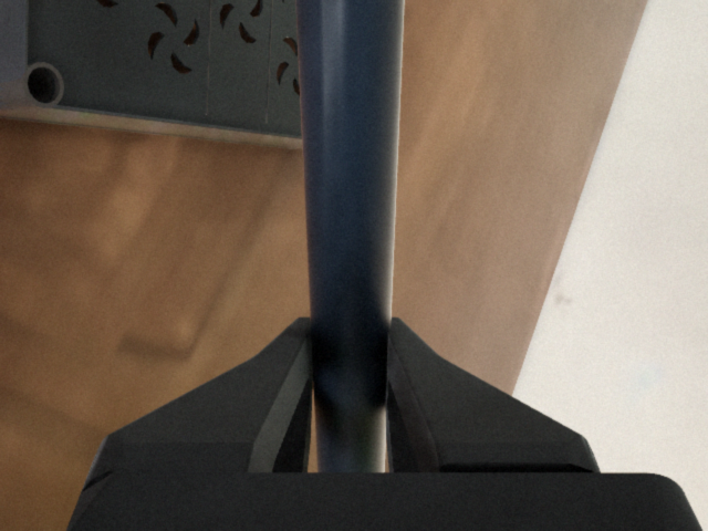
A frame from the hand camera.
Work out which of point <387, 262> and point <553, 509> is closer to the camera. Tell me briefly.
Measured from the camera, the closer of point <387, 262> and point <553, 509> is point <553, 509>.
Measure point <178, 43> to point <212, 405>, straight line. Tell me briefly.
The distance separating point <178, 43> and point <212, 405> is roughly 266 mm.
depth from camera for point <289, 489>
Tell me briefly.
Looking through the camera, point <289, 489> is about 90 mm away.
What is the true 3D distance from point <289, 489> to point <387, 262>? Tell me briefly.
Between point <289, 489> and point <387, 262>, the distance is 60 mm.
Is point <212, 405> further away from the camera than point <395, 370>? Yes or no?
No.
